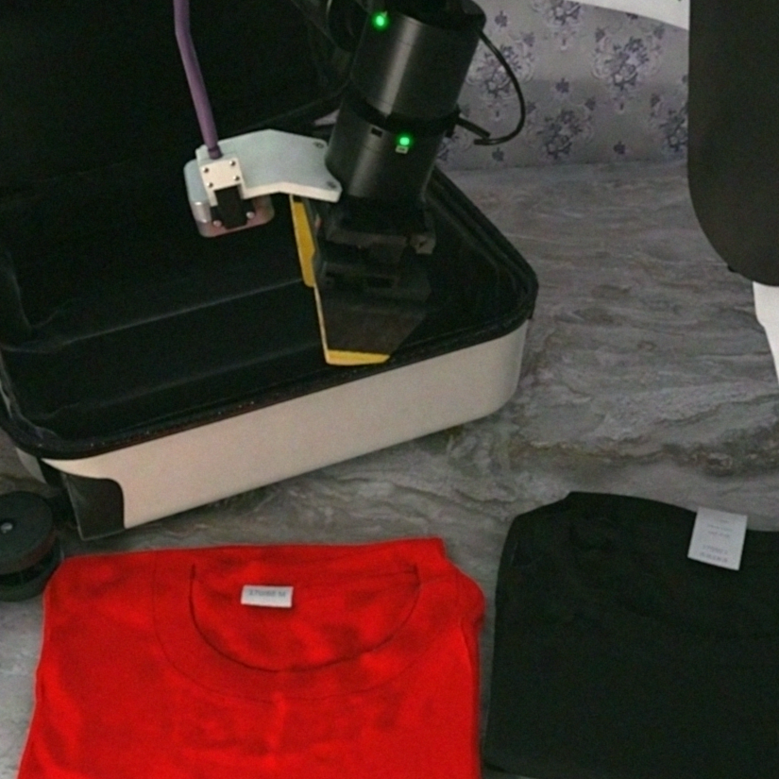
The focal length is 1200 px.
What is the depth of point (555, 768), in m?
0.62
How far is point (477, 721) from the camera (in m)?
0.65
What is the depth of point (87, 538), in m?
0.78
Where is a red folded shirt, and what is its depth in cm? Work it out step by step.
Position in the image: (211, 719)
Edge pixels: (35, 698), (479, 681)
Span in the image = √((479 − 35)² + (698 − 681)²) = 444 px
Real span ≈ 24.9 cm
Depth = focal length × real span / span in the image = 1200 × 24.9 / 444 = 67.3 cm
